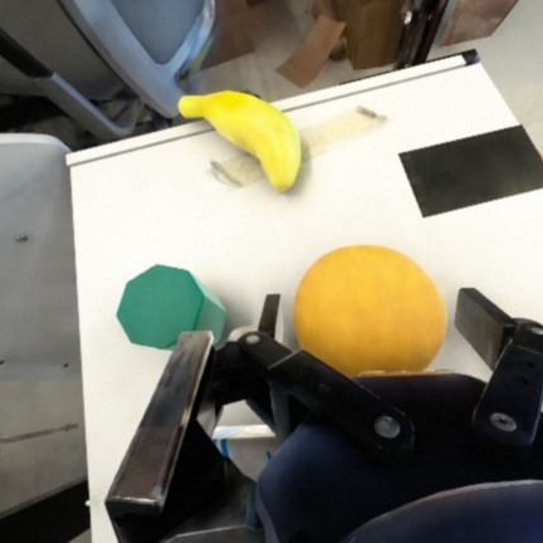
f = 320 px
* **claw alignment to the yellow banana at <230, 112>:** 75 millimeters to the left, then 91 millimeters up
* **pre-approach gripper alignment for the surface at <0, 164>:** 222 millimeters to the left, then 62 millimeters up
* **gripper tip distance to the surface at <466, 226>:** 79 millimeters
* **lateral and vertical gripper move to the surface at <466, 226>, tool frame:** 66 millimeters to the right, then 28 millimeters up
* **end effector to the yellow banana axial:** 57 millimeters
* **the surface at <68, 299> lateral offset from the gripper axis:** 280 millimeters to the left
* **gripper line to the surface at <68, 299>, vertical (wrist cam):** 79 millimeters down
